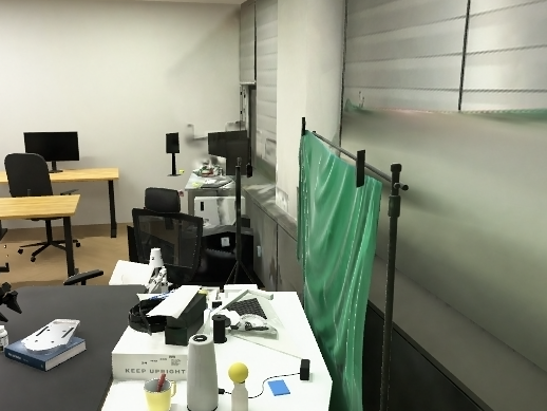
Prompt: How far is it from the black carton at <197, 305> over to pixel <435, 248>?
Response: 1.30 meters

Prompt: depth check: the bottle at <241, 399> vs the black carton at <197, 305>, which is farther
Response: The black carton

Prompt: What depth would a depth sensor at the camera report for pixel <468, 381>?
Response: 2.04 meters

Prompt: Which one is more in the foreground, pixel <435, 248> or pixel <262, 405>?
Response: Pixel <262, 405>

